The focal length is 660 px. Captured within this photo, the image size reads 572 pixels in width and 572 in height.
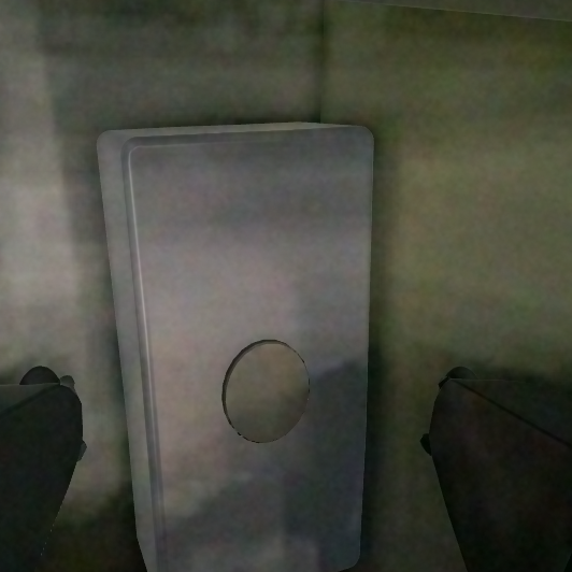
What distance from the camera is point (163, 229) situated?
0.280 feet

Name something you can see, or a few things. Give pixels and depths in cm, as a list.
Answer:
- white block (281, 432): 10.0 cm

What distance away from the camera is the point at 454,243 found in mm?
87

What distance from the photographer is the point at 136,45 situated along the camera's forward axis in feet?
0.333

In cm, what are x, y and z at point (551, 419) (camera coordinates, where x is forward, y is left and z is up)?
(5.9, -2.3, -1.2)

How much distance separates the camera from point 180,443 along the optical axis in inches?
3.71

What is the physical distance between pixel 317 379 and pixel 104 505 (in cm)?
4.8

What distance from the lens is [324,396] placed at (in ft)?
0.337

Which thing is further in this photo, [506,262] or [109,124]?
[109,124]

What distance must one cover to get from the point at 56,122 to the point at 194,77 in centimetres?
2.3

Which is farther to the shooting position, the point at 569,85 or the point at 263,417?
the point at 263,417

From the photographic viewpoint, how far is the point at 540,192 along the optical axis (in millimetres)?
73

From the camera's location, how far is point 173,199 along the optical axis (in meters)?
0.085

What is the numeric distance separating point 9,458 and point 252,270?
41 mm

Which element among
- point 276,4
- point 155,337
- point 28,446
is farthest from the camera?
point 276,4

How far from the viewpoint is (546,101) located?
0.071 meters

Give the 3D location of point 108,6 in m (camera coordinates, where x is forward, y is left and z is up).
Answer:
(0.098, 0.027, 0.042)

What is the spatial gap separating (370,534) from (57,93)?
0.088 meters
